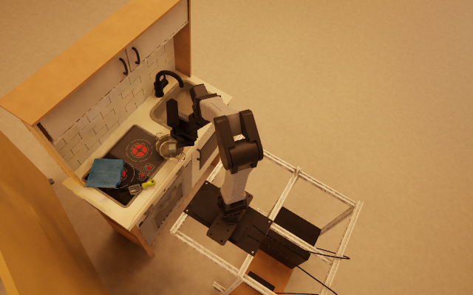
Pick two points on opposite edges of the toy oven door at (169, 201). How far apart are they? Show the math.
Physical size ≈ 32.7 cm
Edges: (143, 237), (191, 173)
Size in the image = √((191 − 143)² + (237 − 173)²) = 80 px
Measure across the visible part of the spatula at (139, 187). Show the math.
Physical size ≈ 8.9 cm
Edges: (129, 191), (155, 182)
Size in the image = √((155 − 129)² + (191 − 182)²) = 28 px
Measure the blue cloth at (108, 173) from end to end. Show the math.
Physical size ≈ 10.5 cm
Edges: (90, 172), (121, 174)
Size in the image = √((121 − 90)² + (174 − 172)²) = 31 px
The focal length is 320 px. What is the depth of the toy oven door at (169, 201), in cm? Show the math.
Depth = focal length × physical size ÷ size in the image = 320 × 32.7 ÷ 80 = 130.8 cm
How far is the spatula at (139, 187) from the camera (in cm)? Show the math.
Depth = focal length × physical size ÷ size in the image = 320 × 8.9 ÷ 28 = 101.7 cm
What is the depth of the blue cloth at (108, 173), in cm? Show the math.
Depth = focal length × physical size ÷ size in the image = 320 × 10.5 ÷ 31 = 108.4 cm
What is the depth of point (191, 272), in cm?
160.9
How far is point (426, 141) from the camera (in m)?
2.197
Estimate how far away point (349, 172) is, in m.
2.006
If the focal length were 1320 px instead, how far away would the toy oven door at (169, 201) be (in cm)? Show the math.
Depth = focal length × physical size ÷ size in the image = 1320 × 32.7 ÷ 80 = 539.6 cm
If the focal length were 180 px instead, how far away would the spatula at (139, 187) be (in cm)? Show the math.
Depth = focal length × physical size ÷ size in the image = 180 × 8.9 ÷ 28 = 57.2 cm
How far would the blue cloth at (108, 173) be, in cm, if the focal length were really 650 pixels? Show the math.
Depth = focal length × physical size ÷ size in the image = 650 × 10.5 ÷ 31 = 220.2 cm
